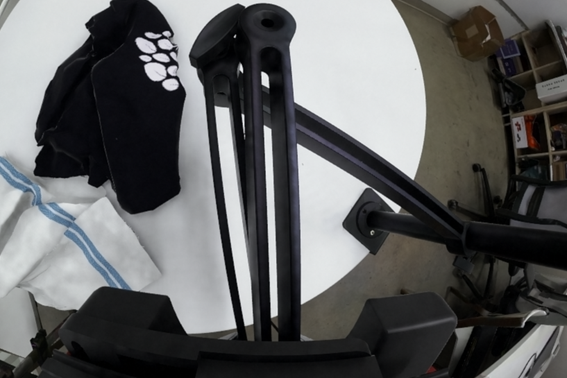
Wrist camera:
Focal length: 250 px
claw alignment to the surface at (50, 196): left 28.7 centimetres, up 4.9 centimetres
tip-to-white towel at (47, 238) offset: left 28.0 centimetres, up 0.2 centimetres, forward 9.9 centimetres
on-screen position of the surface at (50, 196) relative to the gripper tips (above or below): above
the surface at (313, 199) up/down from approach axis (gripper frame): up 1.3 centimetres
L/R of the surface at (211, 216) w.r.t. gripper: left
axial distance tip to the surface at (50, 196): 12.9 centimetres
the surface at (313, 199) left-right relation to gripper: right
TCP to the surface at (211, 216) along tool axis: 19.7 centimetres
